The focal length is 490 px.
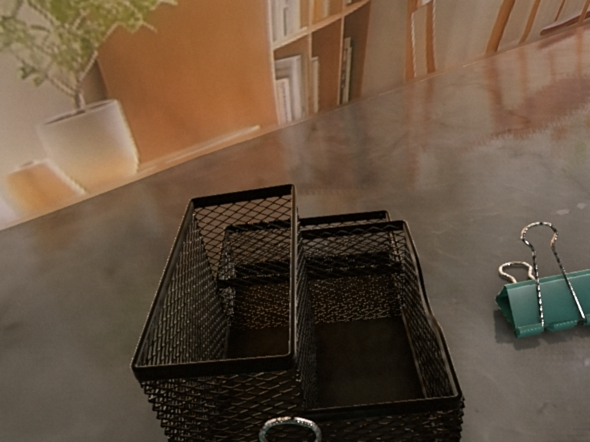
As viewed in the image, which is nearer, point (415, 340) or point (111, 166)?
point (415, 340)

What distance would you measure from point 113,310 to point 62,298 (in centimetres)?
4.5

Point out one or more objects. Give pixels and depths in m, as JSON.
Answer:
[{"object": "black mesh desk organizer", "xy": [303, 335], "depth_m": 0.184}]

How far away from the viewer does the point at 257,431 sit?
16.9cm

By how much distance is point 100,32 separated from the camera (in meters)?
0.393

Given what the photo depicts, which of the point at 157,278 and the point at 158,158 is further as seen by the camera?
the point at 158,158

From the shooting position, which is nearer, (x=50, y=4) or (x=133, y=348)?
(x=133, y=348)

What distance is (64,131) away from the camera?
0.422 m

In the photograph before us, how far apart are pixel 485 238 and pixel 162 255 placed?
22.9cm

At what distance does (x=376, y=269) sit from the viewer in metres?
0.260

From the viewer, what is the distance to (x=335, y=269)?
0.849 ft

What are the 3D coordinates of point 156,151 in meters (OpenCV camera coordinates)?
(-0.133, -0.067, 0.469)

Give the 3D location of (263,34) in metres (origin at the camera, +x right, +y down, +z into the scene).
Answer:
(-0.029, -0.174, 0.454)

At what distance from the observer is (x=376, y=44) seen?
0.522 m

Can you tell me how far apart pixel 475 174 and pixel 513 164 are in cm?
3.5

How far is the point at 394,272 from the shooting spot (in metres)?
0.261

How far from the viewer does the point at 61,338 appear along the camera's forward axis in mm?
304

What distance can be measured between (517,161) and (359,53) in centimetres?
20.5
